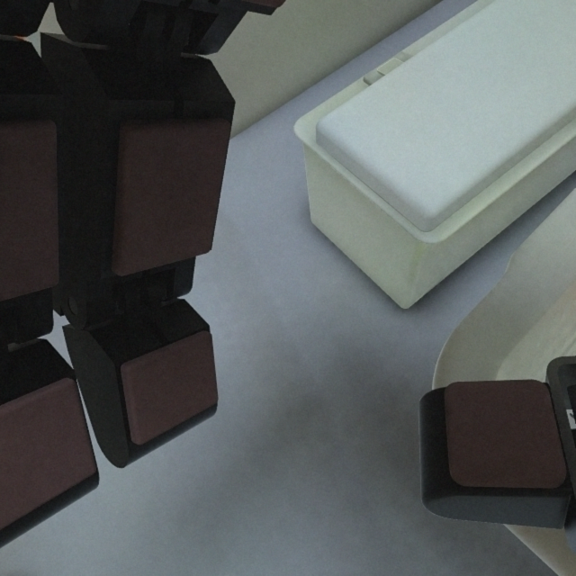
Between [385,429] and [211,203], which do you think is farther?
[385,429]

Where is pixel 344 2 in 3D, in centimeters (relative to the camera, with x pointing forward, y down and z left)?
(33.3, -18.4, -3.6)

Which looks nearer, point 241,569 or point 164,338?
point 164,338

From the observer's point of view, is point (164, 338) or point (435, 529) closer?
point (164, 338)

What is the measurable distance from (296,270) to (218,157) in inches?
7.85

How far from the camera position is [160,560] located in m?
0.237

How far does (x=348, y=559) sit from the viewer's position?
0.229m

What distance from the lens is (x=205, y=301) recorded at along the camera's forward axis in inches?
11.68

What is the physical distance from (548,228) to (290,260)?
15.5 centimetres

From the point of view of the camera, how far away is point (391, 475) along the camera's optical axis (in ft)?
0.800

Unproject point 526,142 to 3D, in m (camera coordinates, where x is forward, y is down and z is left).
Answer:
(0.218, -0.061, -0.100)

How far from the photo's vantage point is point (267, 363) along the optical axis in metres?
0.276

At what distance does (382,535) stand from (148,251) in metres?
0.190

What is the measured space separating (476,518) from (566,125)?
0.195m

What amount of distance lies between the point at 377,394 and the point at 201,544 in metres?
0.109

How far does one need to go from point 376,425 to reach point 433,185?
0.119m

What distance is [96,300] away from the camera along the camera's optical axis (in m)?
0.106

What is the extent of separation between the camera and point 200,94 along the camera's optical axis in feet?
0.317

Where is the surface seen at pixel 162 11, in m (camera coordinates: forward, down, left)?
(0.087, -0.046, 0.021)

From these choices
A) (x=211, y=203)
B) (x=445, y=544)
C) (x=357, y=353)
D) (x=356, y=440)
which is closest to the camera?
(x=211, y=203)

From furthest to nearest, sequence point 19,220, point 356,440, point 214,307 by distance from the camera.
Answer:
1. point 214,307
2. point 356,440
3. point 19,220

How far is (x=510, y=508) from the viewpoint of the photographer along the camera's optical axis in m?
0.101

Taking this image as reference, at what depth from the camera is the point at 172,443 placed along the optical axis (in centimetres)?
26.1
